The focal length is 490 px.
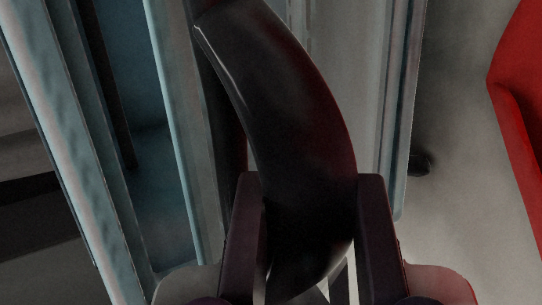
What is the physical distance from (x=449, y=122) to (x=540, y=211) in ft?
0.335

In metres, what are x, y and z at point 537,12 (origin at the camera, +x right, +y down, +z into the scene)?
(0.110, -0.058, 0.193)

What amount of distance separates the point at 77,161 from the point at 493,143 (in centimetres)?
20.4

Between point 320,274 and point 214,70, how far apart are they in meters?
0.060

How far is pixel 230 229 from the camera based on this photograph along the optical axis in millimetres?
100

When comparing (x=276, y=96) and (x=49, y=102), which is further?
(x=49, y=102)

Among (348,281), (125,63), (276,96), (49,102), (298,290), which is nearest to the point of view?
(276,96)

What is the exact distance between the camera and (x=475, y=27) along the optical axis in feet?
0.795

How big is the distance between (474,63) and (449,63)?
0.019m

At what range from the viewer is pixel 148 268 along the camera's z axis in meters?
0.249

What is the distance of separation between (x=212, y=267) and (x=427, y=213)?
0.878ft

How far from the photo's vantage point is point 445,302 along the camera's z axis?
0.085 metres

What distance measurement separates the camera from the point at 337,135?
105 millimetres

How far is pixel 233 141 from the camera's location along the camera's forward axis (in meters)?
0.115

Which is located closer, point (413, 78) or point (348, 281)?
point (413, 78)

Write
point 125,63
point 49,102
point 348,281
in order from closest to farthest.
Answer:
point 49,102 < point 125,63 < point 348,281

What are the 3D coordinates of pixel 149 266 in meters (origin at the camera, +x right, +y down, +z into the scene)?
(-0.060, 0.057, 0.248)

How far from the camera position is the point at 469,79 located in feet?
0.843

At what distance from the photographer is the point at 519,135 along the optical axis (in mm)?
194

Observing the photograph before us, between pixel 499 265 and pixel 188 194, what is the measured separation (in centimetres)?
22.0

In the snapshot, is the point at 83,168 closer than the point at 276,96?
No

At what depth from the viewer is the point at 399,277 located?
8.7 centimetres

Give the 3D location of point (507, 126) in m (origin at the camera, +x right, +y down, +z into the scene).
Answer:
(0.106, -0.012, 0.210)
